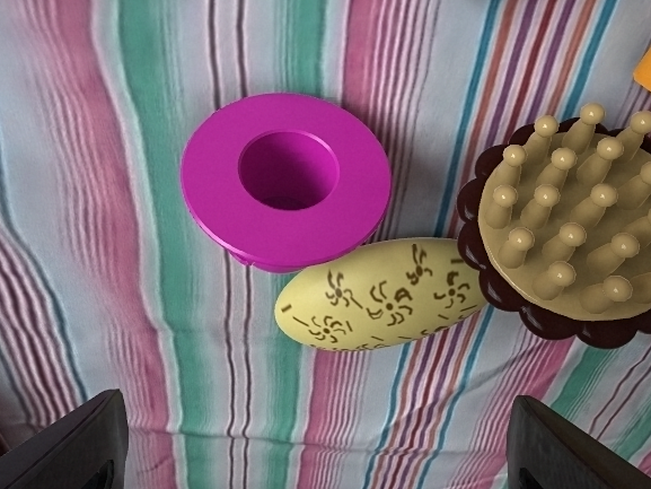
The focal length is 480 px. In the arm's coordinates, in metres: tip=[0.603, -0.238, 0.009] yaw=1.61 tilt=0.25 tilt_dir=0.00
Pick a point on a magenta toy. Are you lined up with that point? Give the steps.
Magenta toy: pixel (248, 159)
Where the gripper would land: (317, 240)
Offset right in the image ≈ -0.020 m
Offset up in the image ≈ 0.019 m
Image right, in the arm's axes = (cos(yaw), sin(yaw)) = (cos(1.61), sin(1.61)) = (-0.039, 0.999)
Image up, in the arm's axes = (-sin(yaw), cos(yaw)) = (-0.999, -0.039)
Move = offset right · image right + offset up · image up = -0.020 · (-0.039, 0.999) + 0.019 · (-0.999, -0.039) = (-0.018, -0.021) m
Goal = tip + move = (0.603, -0.238) + (-0.018, -0.021) = (0.585, -0.259) m
Length of the move = √((-0.018)² + (-0.021)²) = 0.028 m
Lined up (within 0.02 m)? 0.028 ≥ 0.02, so no
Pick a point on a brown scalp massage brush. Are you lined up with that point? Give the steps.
Brown scalp massage brush: pixel (555, 192)
Where the gripper would land: (317, 240)
Offset right in the image ≈ 0.057 m
Offset up in the image ≈ 0.024 m
Image right, in the arm's axes = (cos(yaw), sin(yaw)) = (cos(1.61), sin(1.61)) = (-0.039, 0.999)
Image up, in the arm's axes = (-sin(yaw), cos(yaw)) = (-0.999, -0.039)
Move = offset right · image right + offset up · image up = 0.057 · (-0.039, 0.999) + 0.024 · (-0.999, -0.039) = (-0.026, 0.056) m
Goal = tip + move = (0.603, -0.238) + (-0.026, 0.056) = (0.577, -0.182) m
Length of the move = √((-0.026)² + 0.056²) = 0.062 m
Lined up (within 0.02 m)? 0.062 ≥ 0.02, so no
